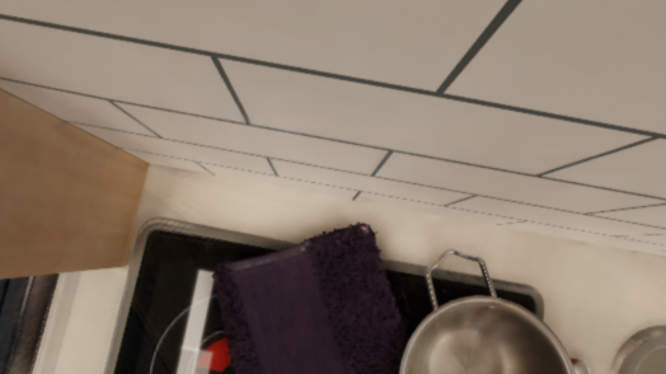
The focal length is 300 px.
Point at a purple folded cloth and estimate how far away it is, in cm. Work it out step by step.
Position in the image: (286, 314)
Edges: (227, 345), (392, 295)
Size in pixels = √((392 - 227)² + (345 - 295)²) = 172 px
True size ≈ 10.1 cm
Depth = focal length × true size / size in pixels = 300 × 10.1 / 172 = 17.6 cm
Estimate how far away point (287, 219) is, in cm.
21.0
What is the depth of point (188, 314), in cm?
19.9
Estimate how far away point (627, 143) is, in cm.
7.1
